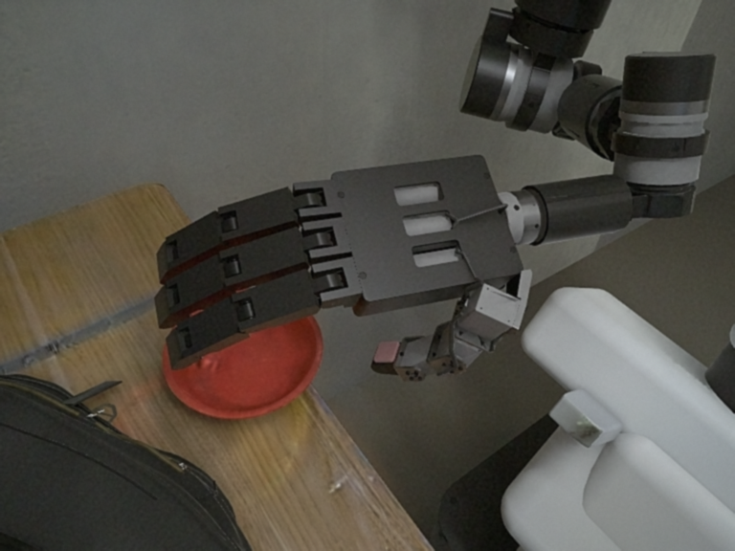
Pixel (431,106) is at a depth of 114.8 cm.
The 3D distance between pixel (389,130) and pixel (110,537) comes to 83.1 cm.
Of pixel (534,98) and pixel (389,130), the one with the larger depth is pixel (389,130).
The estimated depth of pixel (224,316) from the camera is 44.9 cm.
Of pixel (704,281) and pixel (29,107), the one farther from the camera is pixel (704,281).
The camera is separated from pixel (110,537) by 48.7 cm.
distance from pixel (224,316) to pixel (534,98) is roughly 49.3 cm
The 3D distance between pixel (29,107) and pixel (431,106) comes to 67.6 cm.
